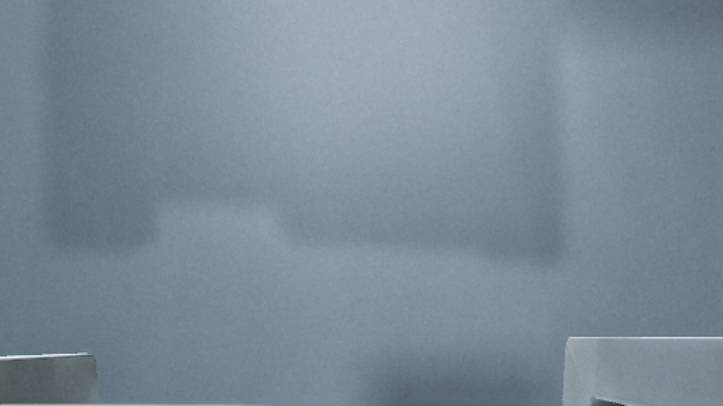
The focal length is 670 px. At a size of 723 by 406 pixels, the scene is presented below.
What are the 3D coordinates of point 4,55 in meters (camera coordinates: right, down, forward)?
(-0.105, -0.044, 0.197)

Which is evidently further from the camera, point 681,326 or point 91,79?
point 91,79

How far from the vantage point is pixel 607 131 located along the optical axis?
0.588 feet

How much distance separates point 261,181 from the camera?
0.186 metres

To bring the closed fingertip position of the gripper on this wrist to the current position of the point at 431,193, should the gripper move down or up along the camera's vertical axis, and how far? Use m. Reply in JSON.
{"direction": "up", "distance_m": 0.036}

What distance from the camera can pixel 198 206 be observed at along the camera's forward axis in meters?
0.187

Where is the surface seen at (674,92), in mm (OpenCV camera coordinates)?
(84, -30, 179)

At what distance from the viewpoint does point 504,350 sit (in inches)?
6.92

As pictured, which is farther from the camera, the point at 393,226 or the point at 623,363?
the point at 393,226

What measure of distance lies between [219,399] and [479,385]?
7.0 centimetres

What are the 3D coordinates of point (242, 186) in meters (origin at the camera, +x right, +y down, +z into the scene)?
(-0.033, -0.005, 0.187)

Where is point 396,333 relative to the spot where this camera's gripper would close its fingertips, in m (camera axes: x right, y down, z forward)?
(0.015, 0.001, 0.052)

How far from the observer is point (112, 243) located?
0.618 feet

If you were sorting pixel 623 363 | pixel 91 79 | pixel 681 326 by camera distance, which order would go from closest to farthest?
1. pixel 623 363
2. pixel 681 326
3. pixel 91 79

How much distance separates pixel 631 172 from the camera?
0.583ft

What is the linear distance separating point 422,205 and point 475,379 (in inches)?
1.90

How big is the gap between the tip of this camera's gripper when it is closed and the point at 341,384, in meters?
0.054

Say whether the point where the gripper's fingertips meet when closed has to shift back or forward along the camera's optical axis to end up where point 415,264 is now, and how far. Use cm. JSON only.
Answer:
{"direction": "forward", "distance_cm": 5.3}

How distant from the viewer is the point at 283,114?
0.188 meters

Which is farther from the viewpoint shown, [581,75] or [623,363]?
[581,75]

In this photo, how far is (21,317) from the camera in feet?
0.618

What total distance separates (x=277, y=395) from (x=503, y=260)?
0.071m

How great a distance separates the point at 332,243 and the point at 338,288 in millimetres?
12

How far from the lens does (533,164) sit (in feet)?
0.591

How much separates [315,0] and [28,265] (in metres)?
0.111

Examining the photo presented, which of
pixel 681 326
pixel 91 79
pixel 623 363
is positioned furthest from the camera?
pixel 91 79

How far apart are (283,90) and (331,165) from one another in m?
0.026
